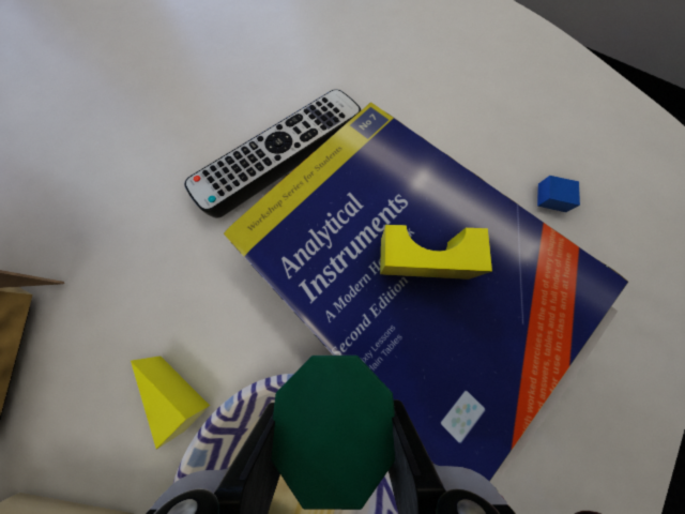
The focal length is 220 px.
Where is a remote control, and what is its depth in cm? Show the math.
Location: (275, 156)
Edges: (195, 203), (352, 99)
Size in the image = sqrt((352 - 195)**2 + (203 - 99)**2) = 188 px
Real size ~ 20.4 cm
Depth = focal length * real size / size in the image = 220 * 20.4 / 188 = 23.9 cm
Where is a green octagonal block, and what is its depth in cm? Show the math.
Location: (336, 412)
Edges: (274, 432), (392, 432)
Size in the image = 392 - 274 = 118 px
Real size ~ 3.7 cm
Depth = focal length * real size / size in the image = 220 * 3.7 / 118 = 6.9 cm
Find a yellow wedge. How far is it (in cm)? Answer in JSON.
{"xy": [172, 404], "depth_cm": 15.8}
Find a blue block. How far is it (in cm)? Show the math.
Location: (556, 186)
Edges: (556, 209), (562, 177)
Size in the image = sqrt((562 - 556)**2 + (209 - 177)**2) = 33 px
Real size ~ 3.2 cm
Depth = focal length * real size / size in the image = 220 * 3.2 / 33 = 21.3 cm
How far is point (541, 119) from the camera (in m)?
0.268
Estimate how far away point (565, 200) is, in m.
0.217
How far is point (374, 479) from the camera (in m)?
0.064
